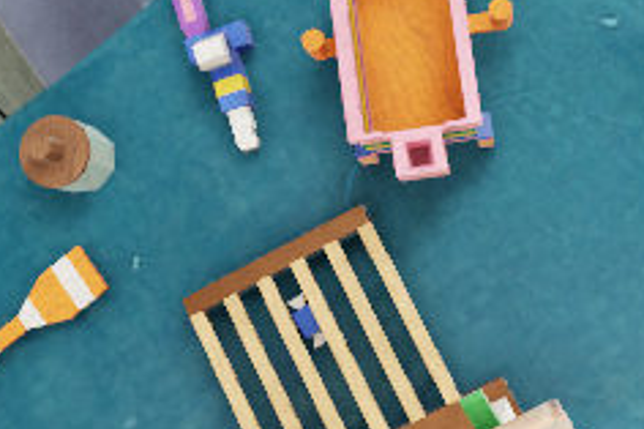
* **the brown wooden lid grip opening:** 50 millimeters.
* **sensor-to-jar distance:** 738 millimeters.
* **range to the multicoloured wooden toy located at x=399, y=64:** 685 millimeters.
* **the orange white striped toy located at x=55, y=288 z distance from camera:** 739 millimeters.
